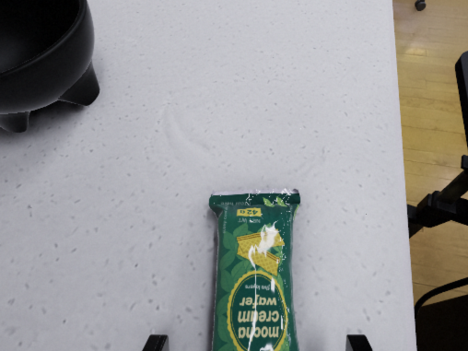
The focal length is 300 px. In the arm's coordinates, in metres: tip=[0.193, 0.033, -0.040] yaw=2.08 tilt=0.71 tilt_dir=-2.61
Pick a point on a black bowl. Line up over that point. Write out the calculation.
Black bowl: at (33, 25)
Spot straight below the gripper: (258, 341)
Error right in the image ≈ -0.184 m
Error up in the image ≈ 0.223 m
Image right, in the arm's axes = (cos(yaw), sin(yaw)) = (cos(2.08), sin(2.08)) = (-0.487, 0.873)
Image up, in the arm's axes = (-sin(yaw), cos(yaw)) = (-0.873, -0.487)
Move = error right × image right + error up × image up = -0.184 × (-0.487, 0.873) + 0.223 × (-0.873, -0.487) = (-0.105, -0.269) m
Goal = tip + move = (0.193, 0.033) + (-0.105, -0.269) = (0.088, -0.236) m
Distance to move = √((-0.105)² + (-0.269)²) = 0.289 m
Already lined up (within 0.02 m)? 0.289 ≥ 0.02, so no
